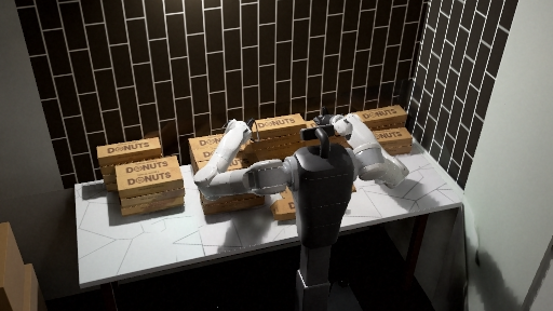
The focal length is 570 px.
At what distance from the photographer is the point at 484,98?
243.1cm

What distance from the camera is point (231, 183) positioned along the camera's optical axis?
2.139 meters

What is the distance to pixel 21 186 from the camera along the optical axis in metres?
2.649

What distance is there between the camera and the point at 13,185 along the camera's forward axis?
103.68 inches

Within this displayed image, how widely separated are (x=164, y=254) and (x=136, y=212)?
283 mm

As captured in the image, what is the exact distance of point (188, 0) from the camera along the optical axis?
237.7 centimetres

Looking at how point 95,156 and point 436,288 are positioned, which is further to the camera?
point 436,288

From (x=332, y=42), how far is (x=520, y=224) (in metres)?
1.155

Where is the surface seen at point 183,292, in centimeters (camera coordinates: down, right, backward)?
(75.8, -51.9, -318.9)

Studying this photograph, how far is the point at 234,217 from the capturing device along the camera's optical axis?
257.7 cm

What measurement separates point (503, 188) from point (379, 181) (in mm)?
608

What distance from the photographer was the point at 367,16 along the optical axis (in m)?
2.693

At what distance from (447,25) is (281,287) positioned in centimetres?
165.3

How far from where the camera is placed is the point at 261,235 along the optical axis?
2489 millimetres

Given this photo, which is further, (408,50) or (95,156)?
(408,50)

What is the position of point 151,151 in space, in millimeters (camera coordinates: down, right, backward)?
(-17, -570, -2624)

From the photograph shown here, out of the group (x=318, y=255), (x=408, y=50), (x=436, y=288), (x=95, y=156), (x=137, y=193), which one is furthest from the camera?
(x=436, y=288)

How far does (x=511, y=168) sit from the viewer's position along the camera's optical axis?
91.00 inches

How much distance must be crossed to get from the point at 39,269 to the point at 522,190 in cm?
235.3

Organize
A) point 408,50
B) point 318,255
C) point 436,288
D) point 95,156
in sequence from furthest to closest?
point 436,288, point 408,50, point 95,156, point 318,255

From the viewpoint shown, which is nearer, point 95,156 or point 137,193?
point 137,193

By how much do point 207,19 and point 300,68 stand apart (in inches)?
20.82

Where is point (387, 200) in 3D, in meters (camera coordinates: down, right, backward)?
(0.210, 0.519, -2.694)
